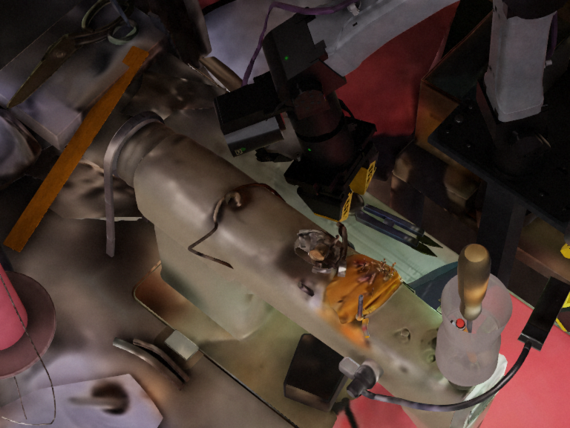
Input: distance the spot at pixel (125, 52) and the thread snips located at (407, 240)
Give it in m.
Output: 0.5
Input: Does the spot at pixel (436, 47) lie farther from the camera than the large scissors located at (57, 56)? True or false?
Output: True.
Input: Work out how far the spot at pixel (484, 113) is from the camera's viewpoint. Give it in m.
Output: 1.6
